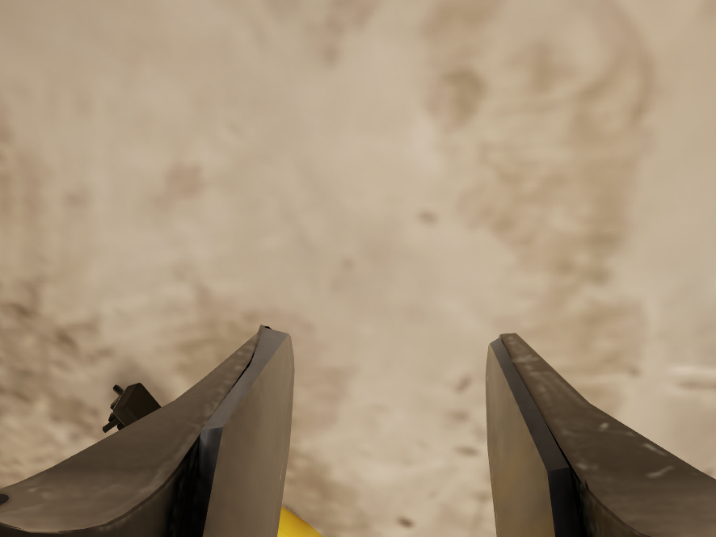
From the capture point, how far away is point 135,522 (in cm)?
7.5

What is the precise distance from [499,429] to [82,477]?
6.5 cm

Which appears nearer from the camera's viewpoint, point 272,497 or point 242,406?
point 242,406

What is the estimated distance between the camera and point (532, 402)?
10.7 centimetres

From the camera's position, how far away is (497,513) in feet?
0.440

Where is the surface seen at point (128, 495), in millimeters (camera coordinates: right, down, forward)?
(-20, 20, 79)

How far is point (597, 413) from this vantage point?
0.102m

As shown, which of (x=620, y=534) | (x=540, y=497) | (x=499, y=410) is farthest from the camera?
(x=499, y=410)

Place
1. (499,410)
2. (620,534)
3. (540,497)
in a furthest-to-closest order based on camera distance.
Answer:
1. (499,410)
2. (540,497)
3. (620,534)

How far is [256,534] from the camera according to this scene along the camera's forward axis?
0.392 feet

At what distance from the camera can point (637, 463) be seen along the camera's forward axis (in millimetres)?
87

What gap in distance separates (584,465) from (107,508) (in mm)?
45

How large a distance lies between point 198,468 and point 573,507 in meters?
0.039

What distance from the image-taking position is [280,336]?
14.2 centimetres

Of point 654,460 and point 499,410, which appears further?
point 499,410

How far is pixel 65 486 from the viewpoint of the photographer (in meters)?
0.082

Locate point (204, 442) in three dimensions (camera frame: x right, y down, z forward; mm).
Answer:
(-16, 19, 96)

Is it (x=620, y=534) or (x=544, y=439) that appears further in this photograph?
(x=544, y=439)

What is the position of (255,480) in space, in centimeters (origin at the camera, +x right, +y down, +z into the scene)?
(-1.3, 2.8, 11.7)

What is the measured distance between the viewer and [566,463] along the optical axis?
8.9 centimetres

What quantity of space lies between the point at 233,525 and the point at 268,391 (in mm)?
25

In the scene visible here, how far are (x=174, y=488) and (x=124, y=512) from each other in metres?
0.014
